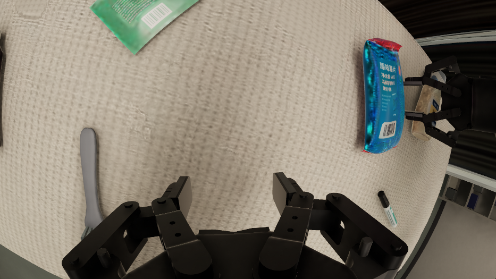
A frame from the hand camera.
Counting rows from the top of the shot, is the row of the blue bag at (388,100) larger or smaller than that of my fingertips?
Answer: smaller
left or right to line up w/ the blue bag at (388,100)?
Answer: right
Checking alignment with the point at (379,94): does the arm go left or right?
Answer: right
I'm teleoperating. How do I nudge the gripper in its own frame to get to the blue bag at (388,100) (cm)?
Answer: 21.0cm right, 7.1cm up, 7.7cm forward
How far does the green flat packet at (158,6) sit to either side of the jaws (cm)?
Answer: 7.4cm left
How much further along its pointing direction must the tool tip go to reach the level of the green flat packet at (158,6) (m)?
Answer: approximately 0.057m
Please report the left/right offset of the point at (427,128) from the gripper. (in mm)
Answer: 300mm right
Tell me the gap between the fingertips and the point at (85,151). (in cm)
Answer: approximately 15.9cm
